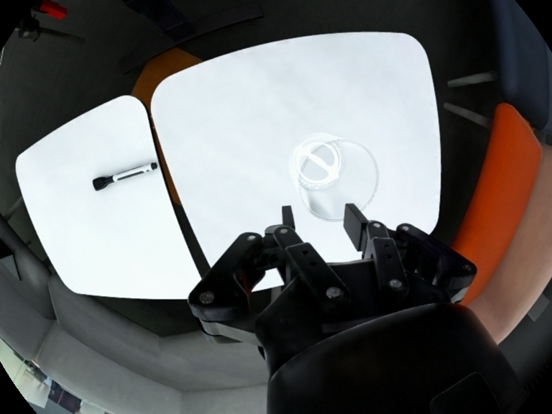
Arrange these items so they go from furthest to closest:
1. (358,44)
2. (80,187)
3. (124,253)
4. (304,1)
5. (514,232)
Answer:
1. (514,232)
2. (304,1)
3. (124,253)
4. (80,187)
5. (358,44)

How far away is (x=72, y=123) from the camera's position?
0.21 m

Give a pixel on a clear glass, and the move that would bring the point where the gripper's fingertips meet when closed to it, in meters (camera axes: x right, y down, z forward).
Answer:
(331,175), offset (0.041, -0.048, 0.110)

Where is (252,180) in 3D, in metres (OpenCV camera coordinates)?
(-0.030, -0.035, 0.280)

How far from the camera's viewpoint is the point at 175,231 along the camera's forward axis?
0.30 m

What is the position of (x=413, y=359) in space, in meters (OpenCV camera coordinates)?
(0.025, 0.028, 0.027)

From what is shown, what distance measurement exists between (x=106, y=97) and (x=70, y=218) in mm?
784

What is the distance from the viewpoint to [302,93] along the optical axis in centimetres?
23.9

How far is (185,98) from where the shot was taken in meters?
0.23

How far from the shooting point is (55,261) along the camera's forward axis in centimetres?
31.5

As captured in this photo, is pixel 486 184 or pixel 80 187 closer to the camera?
pixel 80 187

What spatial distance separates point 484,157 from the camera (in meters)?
0.96

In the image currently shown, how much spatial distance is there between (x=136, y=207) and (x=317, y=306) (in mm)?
308

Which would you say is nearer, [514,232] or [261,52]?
[261,52]

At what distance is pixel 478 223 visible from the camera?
59.8 cm

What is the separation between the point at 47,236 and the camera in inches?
11.31

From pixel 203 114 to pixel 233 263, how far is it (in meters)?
0.21

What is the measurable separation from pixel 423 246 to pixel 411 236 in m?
0.01
